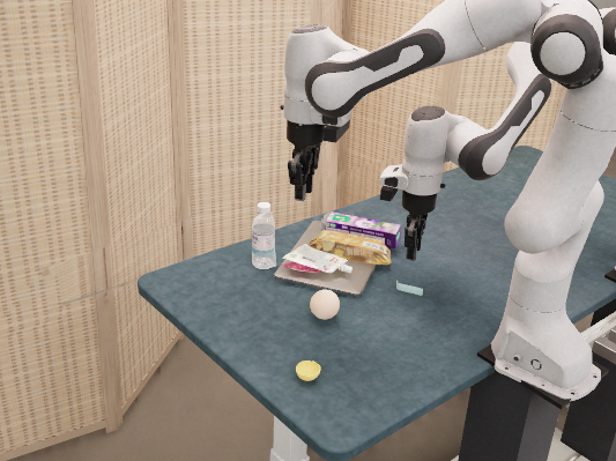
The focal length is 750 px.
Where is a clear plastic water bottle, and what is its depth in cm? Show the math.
Location: (267, 243)
Opposite edges: (264, 213), (264, 268)
Span in the image = 268 - 213 = 55 px
Physical span: about 13.7 cm
Distance from the camera = focal length * physical span / span in the image = 750 * 13.7 / 55 = 186.8 cm
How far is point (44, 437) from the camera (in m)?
2.182
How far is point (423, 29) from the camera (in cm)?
123.5
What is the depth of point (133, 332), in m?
2.308
